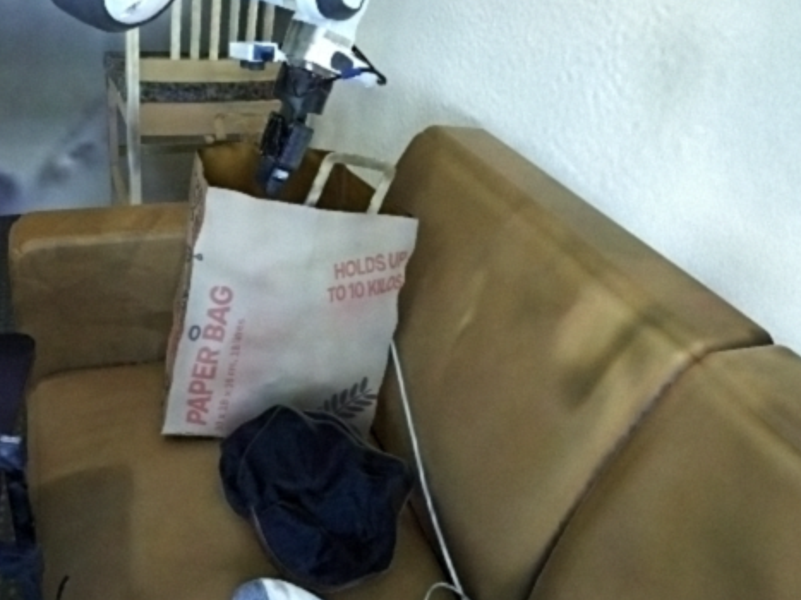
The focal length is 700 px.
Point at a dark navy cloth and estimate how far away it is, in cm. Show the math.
Pixel: (271, 467)
Endpoints: (219, 472), (397, 523)
Size in pixels = √((397 - 219)² + (523 - 472)²) = 185 px
True size ≈ 24.1 cm
Distance = focal length × true size / size in pixels = 700 × 24.1 / 185 = 91.2 cm
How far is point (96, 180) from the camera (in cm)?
245.7
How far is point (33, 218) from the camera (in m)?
1.06
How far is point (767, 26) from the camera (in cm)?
70.4
